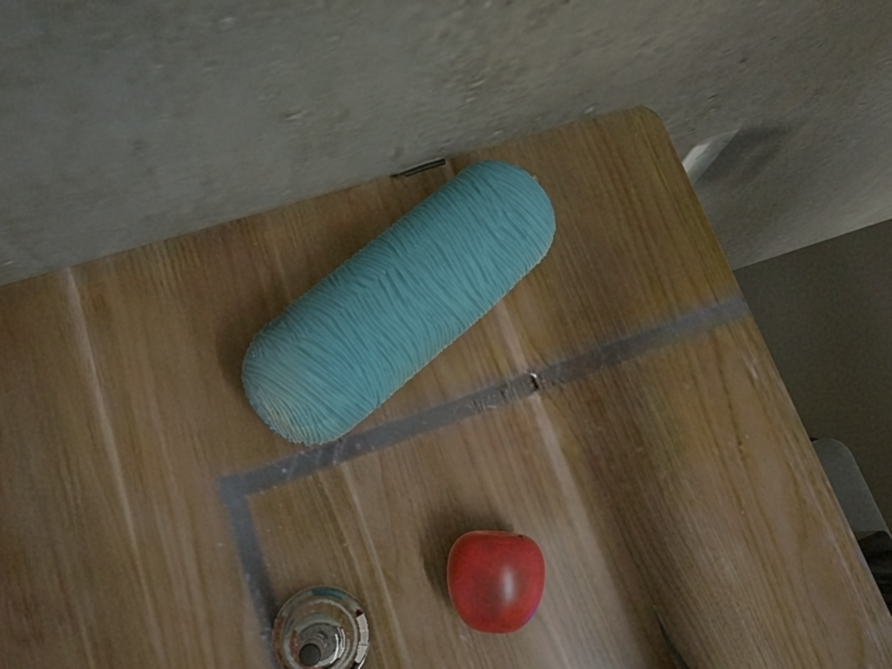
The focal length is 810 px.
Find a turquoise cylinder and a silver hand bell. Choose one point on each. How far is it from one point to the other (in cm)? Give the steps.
Turquoise cylinder: pixel (395, 275), depth ≈ 60.7 cm
Silver hand bell: pixel (328, 619), depth ≈ 58.7 cm
Offset across the image ≈ 25.7 cm
Depth offset = 60.7 − 58.7 = 2.0 cm
Distance = √(offset across the image² + depth offset²) = √(25.7² + 2.0²) = 25.8 cm
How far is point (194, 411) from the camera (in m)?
0.666
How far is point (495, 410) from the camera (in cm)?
68.9
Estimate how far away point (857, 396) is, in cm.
165.5
